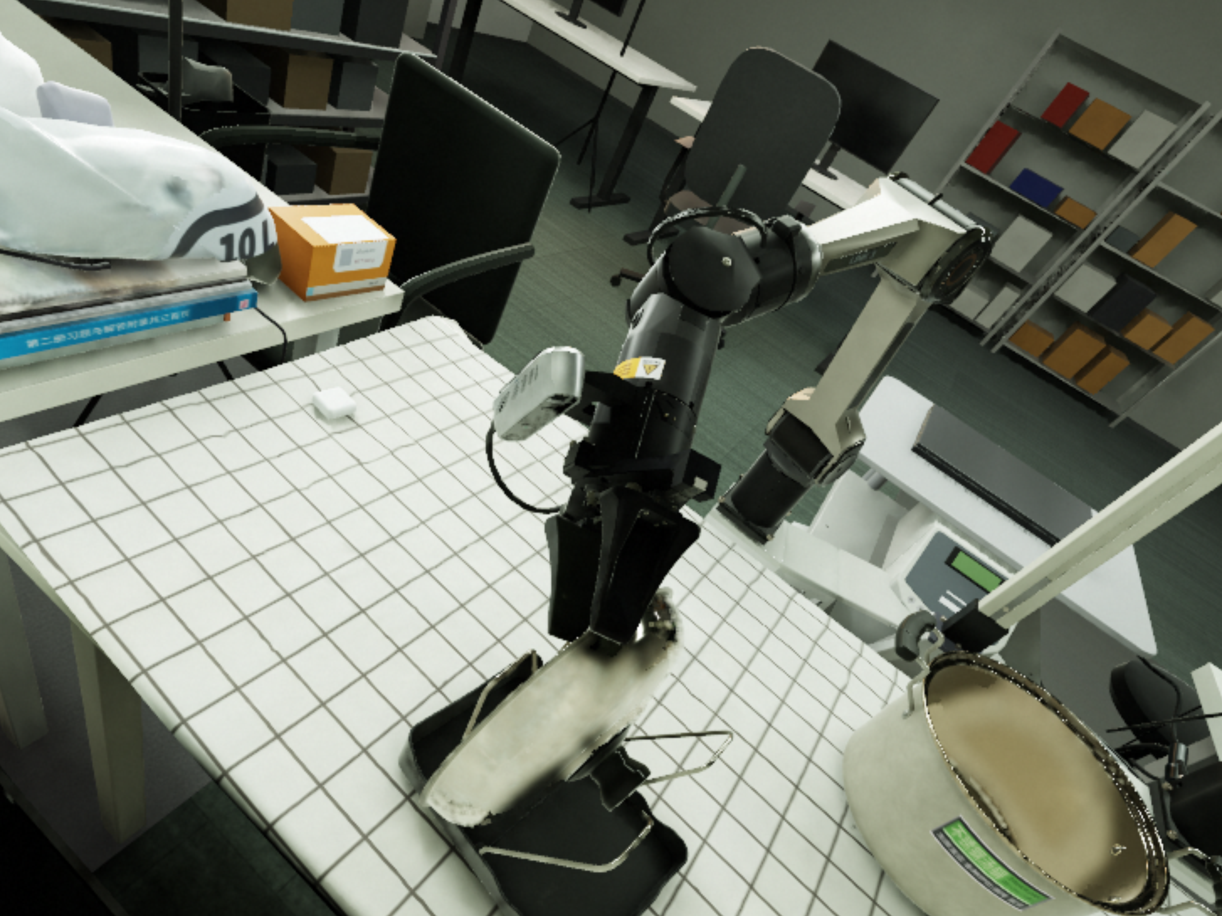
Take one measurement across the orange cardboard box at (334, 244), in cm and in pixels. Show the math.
True span ≈ 12.1 cm
Endpoints: (329, 205), (342, 295)
Apparent span = √((342 − 329)² + (295 − 205)²) = 91 px
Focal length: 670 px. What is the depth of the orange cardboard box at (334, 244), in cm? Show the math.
Depth = focal length × true span / apparent span = 670 × 12.1 / 91 = 89.1 cm
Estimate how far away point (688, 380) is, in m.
0.386
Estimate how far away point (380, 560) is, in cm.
61.7
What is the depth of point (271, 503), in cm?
61.5
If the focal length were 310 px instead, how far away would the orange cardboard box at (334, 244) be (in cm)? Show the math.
Depth = focal length × true span / apparent span = 310 × 12.1 / 91 = 41.2 cm
